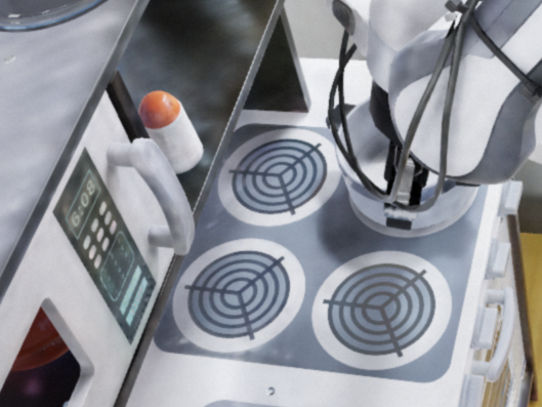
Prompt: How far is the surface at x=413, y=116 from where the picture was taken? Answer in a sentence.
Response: From the lens, the surface at x=413, y=116 is about 644 mm away.

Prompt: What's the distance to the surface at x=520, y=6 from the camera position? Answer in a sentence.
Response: As far as I can tell, the surface at x=520, y=6 is 585 mm from the camera.

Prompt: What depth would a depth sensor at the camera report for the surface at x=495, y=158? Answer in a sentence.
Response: The range from the camera to the surface at x=495, y=158 is 656 mm.

